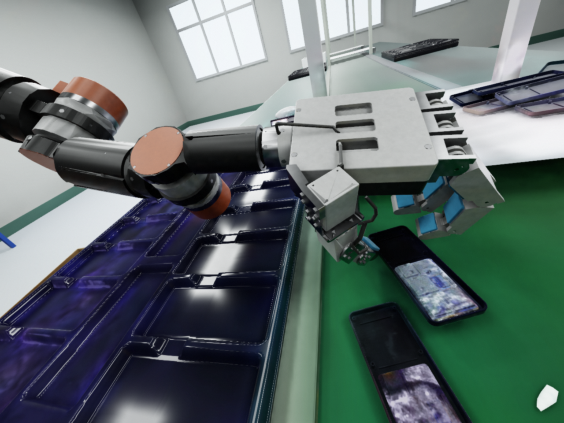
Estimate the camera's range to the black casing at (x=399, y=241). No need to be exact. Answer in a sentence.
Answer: The z-distance from the camera to the black casing at (x=399, y=241) is 11 inches.
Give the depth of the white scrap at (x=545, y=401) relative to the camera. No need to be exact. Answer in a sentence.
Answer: The photo places the white scrap at (x=545, y=401) at a depth of 6 inches.
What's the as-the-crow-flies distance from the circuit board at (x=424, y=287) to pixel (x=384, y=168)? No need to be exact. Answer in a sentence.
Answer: Taking depth into account, the circuit board at (x=424, y=287) and pixel (x=384, y=168) are 5 inches apart.
